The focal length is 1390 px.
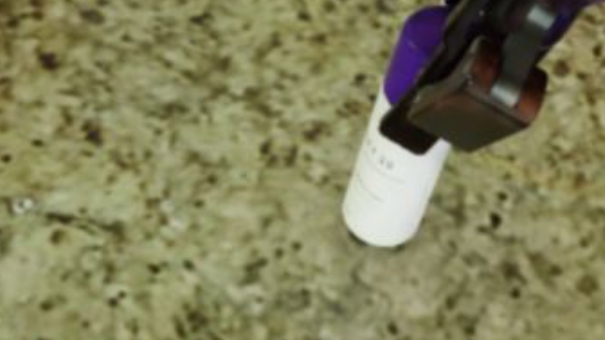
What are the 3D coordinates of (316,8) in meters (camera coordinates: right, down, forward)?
(0.007, -0.083, 0.710)

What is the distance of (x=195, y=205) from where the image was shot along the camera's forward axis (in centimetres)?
62.4

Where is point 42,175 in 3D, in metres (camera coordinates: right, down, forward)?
(-0.116, 0.002, 0.620)

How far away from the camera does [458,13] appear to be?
19.31 inches

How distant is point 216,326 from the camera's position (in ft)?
1.933

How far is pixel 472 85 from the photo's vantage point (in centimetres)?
44.9

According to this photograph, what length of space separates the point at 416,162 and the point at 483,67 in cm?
12.0

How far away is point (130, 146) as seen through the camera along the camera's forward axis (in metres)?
0.638

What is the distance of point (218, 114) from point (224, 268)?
0.283 feet

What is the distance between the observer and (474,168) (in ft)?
2.177

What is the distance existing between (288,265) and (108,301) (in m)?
0.081

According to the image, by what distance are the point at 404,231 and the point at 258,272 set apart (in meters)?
0.066

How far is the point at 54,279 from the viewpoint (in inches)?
23.23

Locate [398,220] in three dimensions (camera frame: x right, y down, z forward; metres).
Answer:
(0.041, 0.022, 0.596)

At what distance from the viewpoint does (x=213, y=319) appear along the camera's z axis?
591 millimetres

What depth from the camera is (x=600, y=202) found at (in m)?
0.664
